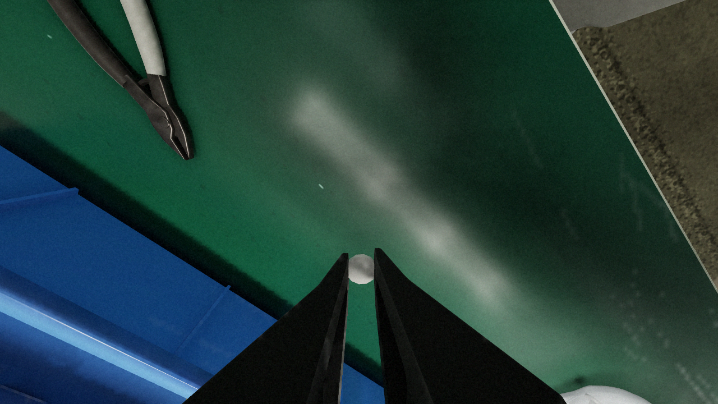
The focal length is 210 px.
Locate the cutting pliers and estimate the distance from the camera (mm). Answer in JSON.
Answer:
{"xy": [139, 22], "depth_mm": 115}

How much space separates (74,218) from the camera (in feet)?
0.49

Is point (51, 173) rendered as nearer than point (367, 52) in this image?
No

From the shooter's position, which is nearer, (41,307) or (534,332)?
(41,307)

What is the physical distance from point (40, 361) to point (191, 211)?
29.3 cm

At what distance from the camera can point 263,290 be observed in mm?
201

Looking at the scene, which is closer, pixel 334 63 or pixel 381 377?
pixel 334 63

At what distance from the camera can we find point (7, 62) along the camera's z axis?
0.13 meters

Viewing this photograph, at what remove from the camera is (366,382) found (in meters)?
0.23

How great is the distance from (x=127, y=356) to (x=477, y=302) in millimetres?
247

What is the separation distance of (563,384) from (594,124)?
0.29 m

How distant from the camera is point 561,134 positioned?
0.14m

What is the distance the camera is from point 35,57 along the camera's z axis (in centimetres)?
13.2

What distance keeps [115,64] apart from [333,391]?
0.20 m

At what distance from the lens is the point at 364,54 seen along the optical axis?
4.95 inches

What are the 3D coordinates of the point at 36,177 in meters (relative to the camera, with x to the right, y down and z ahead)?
(-0.226, -0.017, 0.150)

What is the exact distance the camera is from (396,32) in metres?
0.12

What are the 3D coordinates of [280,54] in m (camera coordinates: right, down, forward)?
(-0.047, -0.088, 0.127)
